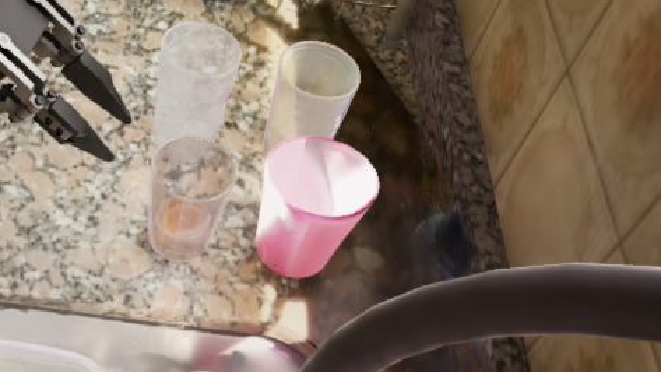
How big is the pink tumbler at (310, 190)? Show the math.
Actual size ≈ 11.7 cm
Opposite edges: (259, 257), (346, 144)
Apparent size = √((346 - 259)² + (257 - 144)²) = 143 px
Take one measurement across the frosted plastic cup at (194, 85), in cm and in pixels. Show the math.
Actual size ≈ 6.3 cm
Opposite edges: (156, 82), (231, 89)
Apparent size = √((231 - 156)² + (89 - 82)²) = 75 px
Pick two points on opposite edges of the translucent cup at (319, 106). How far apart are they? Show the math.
Actual size ≈ 6.4 cm
Opposite edges: (272, 96), (346, 112)
Apparent size = √((346 - 272)² + (112 - 96)²) = 76 px
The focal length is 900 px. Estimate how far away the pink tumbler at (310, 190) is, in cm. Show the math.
Distance = focal length × actual size / apparent size = 900 × 11.7 / 143 = 73.6 cm
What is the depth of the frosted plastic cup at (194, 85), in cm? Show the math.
Distance = focal length × actual size / apparent size = 900 × 6.3 / 75 = 75.6 cm
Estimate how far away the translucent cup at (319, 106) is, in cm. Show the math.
Distance = focal length × actual size / apparent size = 900 × 6.4 / 76 = 75.8 cm
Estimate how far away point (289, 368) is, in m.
0.74
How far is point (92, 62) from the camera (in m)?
0.62
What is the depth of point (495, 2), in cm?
80.0
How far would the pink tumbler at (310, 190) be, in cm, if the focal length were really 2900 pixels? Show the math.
Distance = focal length × actual size / apparent size = 2900 × 11.7 / 143 = 237.3 cm
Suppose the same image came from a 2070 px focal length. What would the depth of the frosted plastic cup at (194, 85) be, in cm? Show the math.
Distance = focal length × actual size / apparent size = 2070 × 6.3 / 75 = 173.9 cm
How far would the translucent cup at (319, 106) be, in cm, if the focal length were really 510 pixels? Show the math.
Distance = focal length × actual size / apparent size = 510 × 6.4 / 76 = 42.9 cm
